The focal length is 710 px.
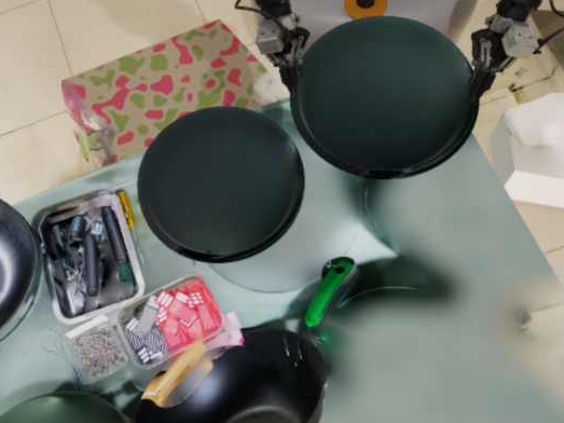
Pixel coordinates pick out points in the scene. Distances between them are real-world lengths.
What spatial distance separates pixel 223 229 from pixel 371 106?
0.37 meters

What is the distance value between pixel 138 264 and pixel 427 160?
0.57 m

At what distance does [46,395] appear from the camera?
1219mm

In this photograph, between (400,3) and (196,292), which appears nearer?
(196,292)

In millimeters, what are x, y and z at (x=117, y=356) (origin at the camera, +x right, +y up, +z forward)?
(-320, -281, 1326)

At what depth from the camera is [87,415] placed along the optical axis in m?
1.15

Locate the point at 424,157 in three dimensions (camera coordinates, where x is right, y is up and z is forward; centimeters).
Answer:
(25.1, 9.7, 133.8)

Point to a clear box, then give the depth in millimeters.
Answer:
(84, 328), 1342 millimeters

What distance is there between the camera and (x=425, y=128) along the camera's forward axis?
137.6cm

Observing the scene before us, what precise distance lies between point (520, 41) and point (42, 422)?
1.00 m

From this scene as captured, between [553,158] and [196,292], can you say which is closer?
[196,292]

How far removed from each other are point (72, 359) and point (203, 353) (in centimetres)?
25.6

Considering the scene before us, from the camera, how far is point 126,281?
136.1 cm

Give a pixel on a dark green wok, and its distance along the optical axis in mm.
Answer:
[398,86], 1413 mm

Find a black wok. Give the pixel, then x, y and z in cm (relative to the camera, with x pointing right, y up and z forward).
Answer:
(257,422), at (-4.8, -37.2, 124.2)

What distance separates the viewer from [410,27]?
1372 millimetres

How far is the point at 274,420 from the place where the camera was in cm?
123.6

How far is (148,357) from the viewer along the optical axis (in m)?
1.30

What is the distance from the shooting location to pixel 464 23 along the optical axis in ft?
5.75
